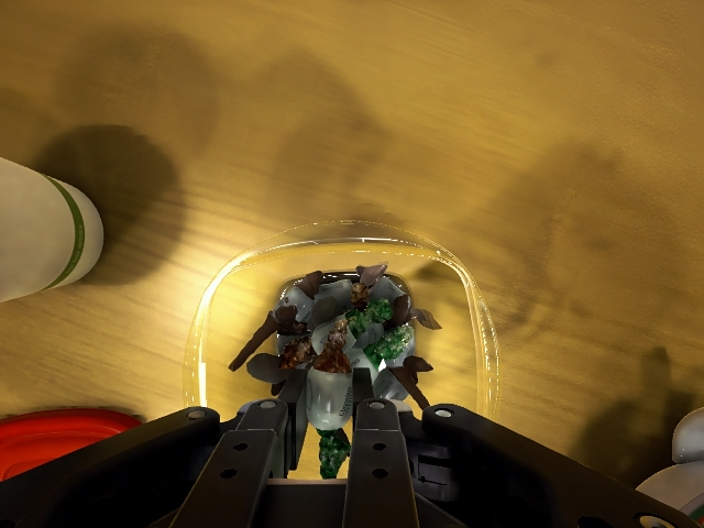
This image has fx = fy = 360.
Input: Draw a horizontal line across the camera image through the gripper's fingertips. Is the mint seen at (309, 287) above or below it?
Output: above
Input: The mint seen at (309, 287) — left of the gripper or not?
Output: yes
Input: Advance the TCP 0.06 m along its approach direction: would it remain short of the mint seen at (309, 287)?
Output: no
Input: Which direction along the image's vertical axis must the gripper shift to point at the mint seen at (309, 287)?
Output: up
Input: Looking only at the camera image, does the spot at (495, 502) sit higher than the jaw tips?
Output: no
